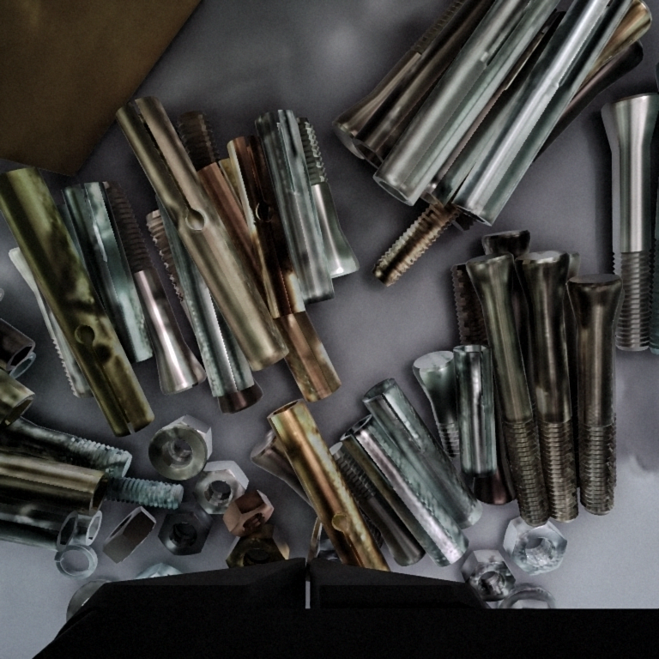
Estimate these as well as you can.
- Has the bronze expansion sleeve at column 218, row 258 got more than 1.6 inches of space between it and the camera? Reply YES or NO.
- YES
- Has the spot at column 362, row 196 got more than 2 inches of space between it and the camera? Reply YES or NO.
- YES
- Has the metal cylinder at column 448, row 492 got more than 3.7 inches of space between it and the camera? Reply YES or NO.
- YES
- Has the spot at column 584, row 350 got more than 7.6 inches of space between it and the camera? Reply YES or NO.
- NO
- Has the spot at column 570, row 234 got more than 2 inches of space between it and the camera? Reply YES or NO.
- YES
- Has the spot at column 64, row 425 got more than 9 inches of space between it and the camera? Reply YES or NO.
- NO
